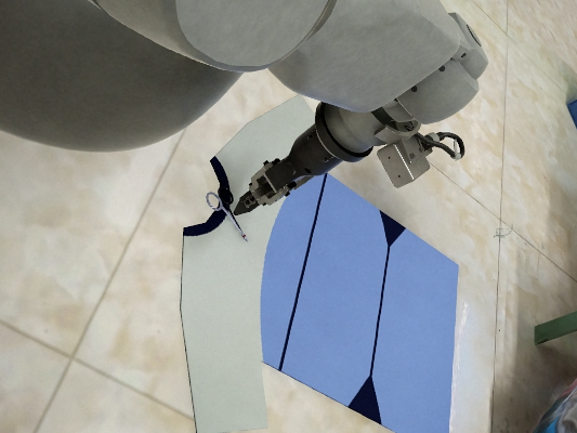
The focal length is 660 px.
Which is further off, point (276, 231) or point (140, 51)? Point (276, 231)
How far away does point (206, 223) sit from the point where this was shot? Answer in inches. ~31.0 inches
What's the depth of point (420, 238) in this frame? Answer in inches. ~40.6 inches
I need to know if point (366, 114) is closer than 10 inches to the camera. Nope
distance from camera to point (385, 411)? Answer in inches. ~32.9 inches
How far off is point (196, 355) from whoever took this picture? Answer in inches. ~27.8 inches
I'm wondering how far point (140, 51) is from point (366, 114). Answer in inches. ~8.1 inches
